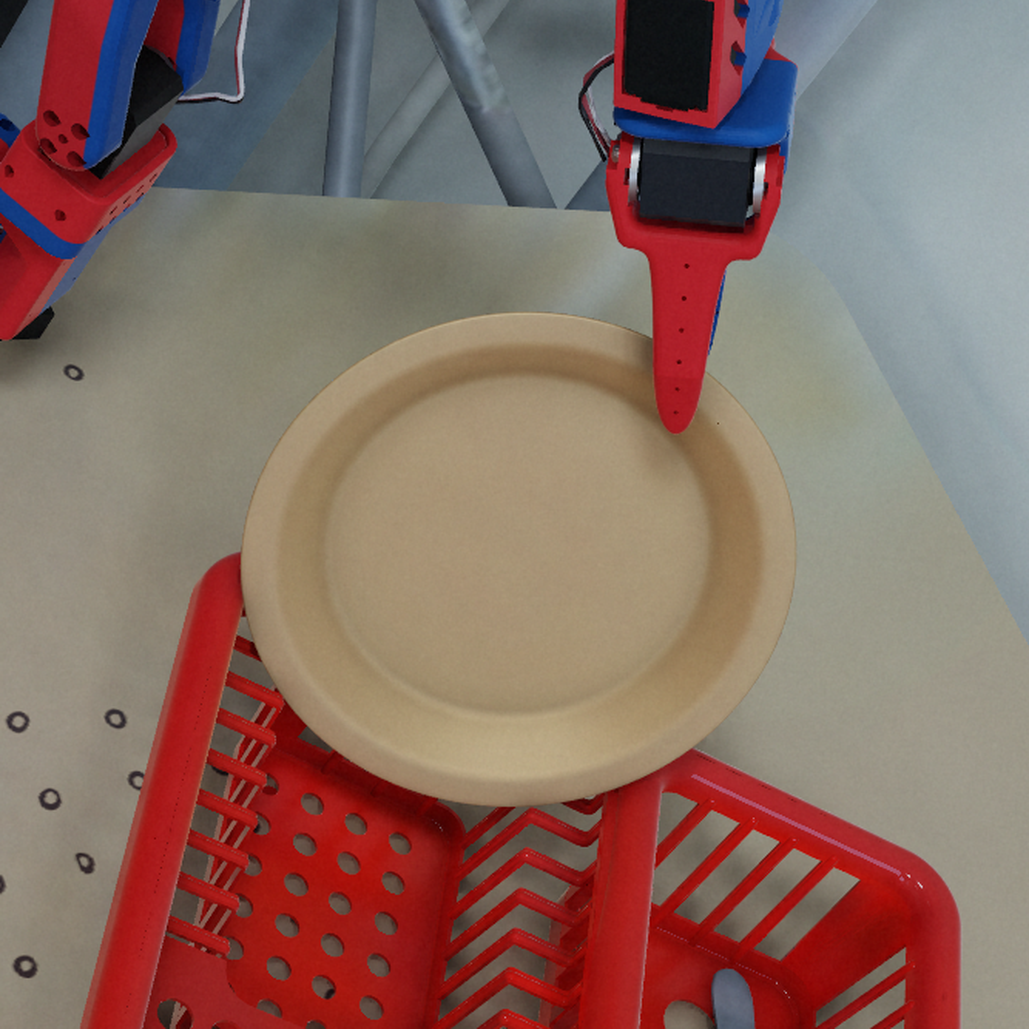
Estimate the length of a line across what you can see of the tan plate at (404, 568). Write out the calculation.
Actual size ≈ 16.6 cm
Edge pixels: (240, 559), (795, 559)
Size in the image = 795 − 240 = 555 px
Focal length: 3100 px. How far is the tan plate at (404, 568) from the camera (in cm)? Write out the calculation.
Distance from the camera = focal length × actual size ÷ size in the image = 3100 × 16.6 ÷ 555 = 92.7 cm
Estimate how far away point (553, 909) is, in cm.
93.5
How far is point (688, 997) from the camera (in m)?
1.009
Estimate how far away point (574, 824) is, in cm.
103.6
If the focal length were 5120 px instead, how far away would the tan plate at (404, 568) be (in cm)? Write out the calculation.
Distance from the camera = focal length × actual size ÷ size in the image = 5120 × 16.6 ÷ 555 = 153.1 cm
